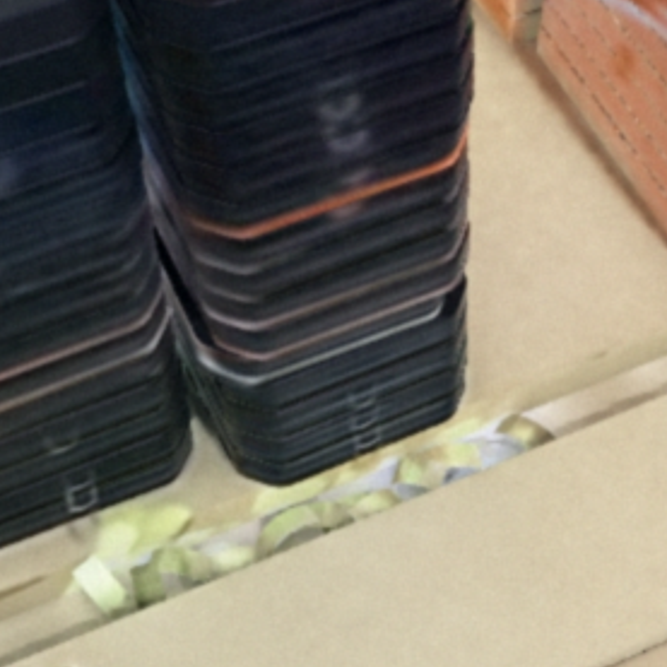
[request] In three-dimensional space, how far apart are the beige board located at (225, 665) and the black case located at (87, 477)?
[reply] 2.9 inches.
[request] Depth reading at the black case located at (87, 477)?
[reply] 20.3 inches.
[request] How far would I have to move to get from the spot at (184, 641) to the spot at (362, 203) in a straight line?
[reply] 6.1 inches.
[request] Say the depth of the beige board located at (225, 665).
[reply] 19.7 inches.
